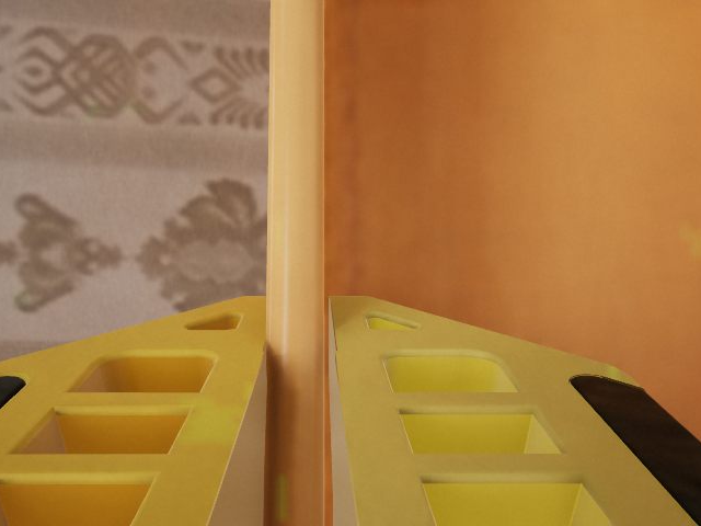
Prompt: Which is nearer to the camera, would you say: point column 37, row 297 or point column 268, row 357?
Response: point column 268, row 357

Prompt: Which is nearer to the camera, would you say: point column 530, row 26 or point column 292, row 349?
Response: point column 292, row 349

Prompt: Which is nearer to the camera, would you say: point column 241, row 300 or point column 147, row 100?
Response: point column 241, row 300

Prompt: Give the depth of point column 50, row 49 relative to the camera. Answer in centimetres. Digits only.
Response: 28.8

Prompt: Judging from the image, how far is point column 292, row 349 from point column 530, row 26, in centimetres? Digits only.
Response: 11.3

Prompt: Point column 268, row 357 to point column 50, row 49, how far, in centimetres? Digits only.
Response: 25.0

